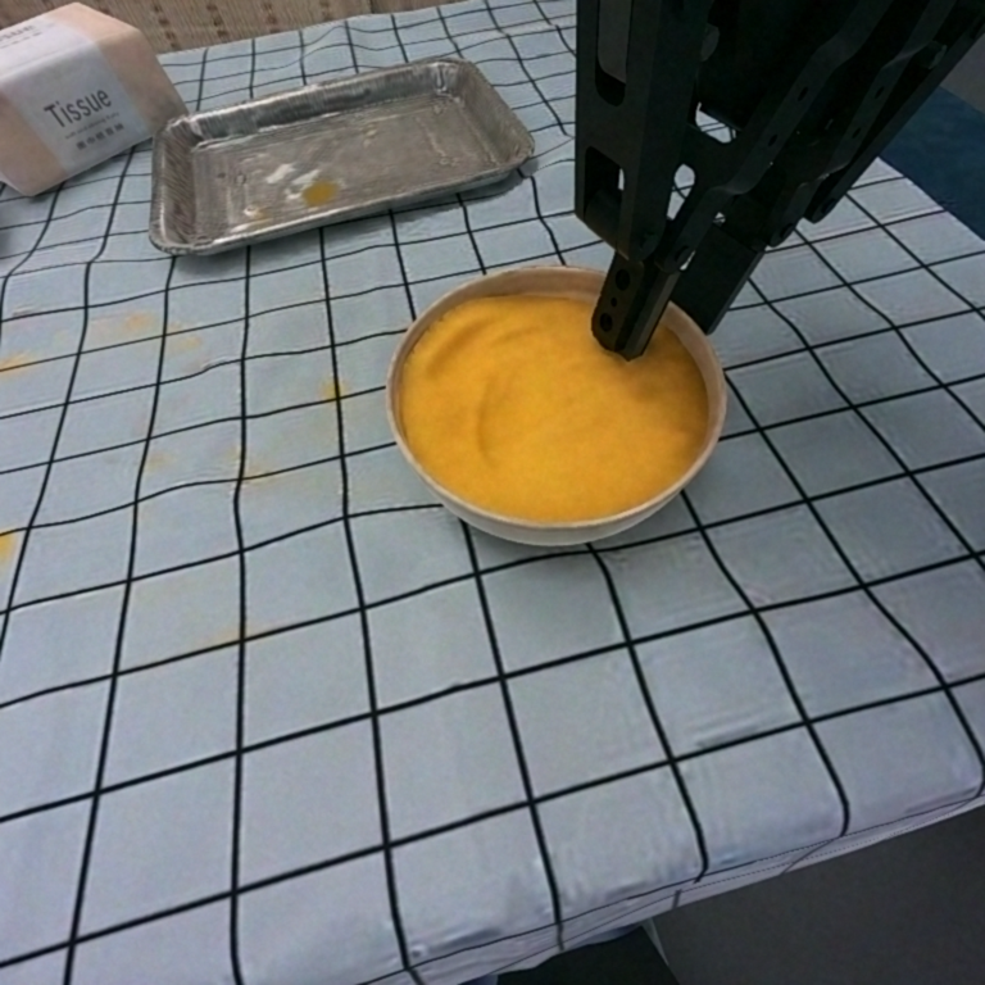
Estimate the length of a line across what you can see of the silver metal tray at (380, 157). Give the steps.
Actual size ≈ 25.5 cm
Opposite edges: (151, 195), (508, 106)
Apparent size = √((508 - 151)² + (195 - 106)²) = 368 px
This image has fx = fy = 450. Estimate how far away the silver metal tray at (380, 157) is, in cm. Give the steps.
Depth = focal length × actual size / apparent size = 450 × 25.5 / 368 = 31.2 cm
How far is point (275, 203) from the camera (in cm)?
31.7
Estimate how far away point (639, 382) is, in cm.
16.5
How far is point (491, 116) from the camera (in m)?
0.336
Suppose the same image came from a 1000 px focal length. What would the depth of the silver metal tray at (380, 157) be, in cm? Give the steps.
Depth = focal length × actual size / apparent size = 1000 × 25.5 / 368 = 69.3 cm
